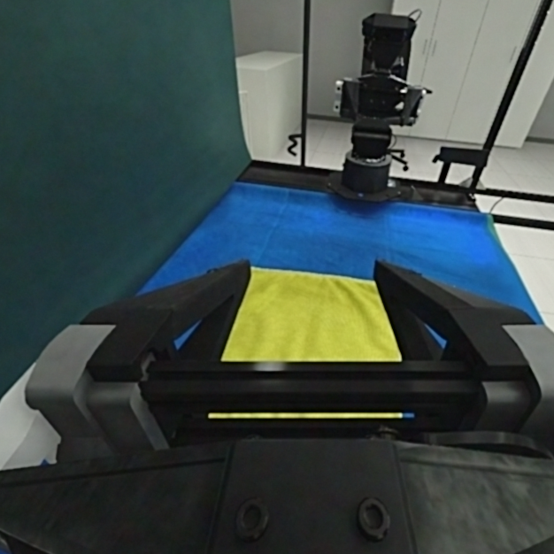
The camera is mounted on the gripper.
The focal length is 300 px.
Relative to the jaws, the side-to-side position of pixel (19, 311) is 351 millimetres left.
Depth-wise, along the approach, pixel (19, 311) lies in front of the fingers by 129 millimetres.
